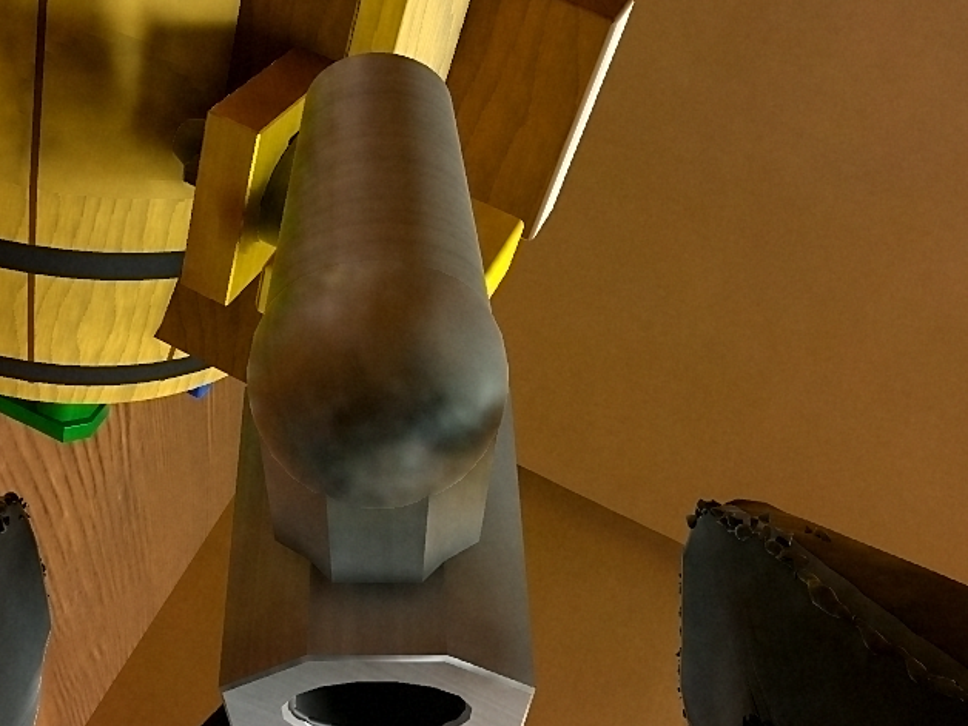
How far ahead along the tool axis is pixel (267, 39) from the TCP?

10.6 cm.

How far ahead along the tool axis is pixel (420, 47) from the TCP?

11.0 cm.

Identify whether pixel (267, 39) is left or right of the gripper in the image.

Left.

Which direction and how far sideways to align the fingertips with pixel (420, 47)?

Right: 0.8 cm.

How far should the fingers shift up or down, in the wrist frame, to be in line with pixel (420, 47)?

Up: 1.6 cm.

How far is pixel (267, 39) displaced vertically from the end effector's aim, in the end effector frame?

Up: 1.8 cm.

